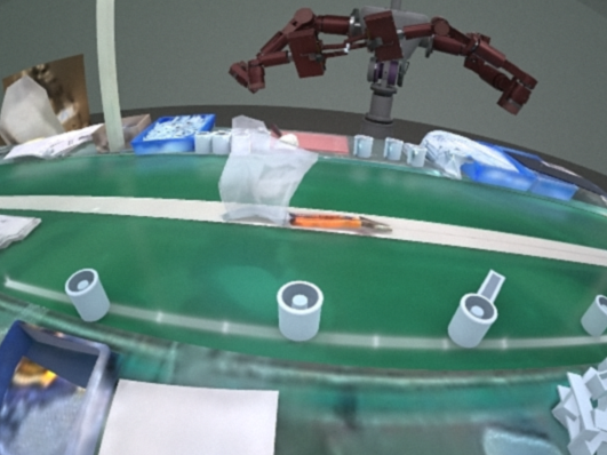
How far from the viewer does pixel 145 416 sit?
10.50 inches

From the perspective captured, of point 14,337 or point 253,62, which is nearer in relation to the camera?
point 14,337

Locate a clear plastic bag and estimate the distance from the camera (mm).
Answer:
(244,190), 552 mm

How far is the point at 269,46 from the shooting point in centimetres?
122.1

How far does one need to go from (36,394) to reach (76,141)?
1049 mm

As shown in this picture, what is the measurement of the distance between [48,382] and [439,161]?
1050 millimetres

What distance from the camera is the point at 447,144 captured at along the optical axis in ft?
2.922

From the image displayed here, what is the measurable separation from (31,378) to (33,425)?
71mm

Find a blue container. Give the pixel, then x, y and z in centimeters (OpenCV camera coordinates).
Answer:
(549,188), at (81.8, -15.5, 84.4)

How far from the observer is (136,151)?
0.908 metres

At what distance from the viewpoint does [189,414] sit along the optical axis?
276 mm

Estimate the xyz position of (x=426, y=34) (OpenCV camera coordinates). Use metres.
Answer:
(0.353, -0.594, 0.796)

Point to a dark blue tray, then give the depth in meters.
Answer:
(57, 354), 0.321 meters

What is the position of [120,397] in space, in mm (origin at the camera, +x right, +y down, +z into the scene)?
(-210, 181, 281)

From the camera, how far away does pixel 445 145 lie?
35.11 inches

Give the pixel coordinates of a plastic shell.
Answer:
(471, 319)

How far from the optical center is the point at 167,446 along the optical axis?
0.243 metres

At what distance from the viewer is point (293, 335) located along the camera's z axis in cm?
37.7

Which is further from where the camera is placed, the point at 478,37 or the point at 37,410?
the point at 478,37

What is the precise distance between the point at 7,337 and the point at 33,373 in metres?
0.065

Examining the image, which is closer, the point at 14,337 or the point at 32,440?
the point at 32,440
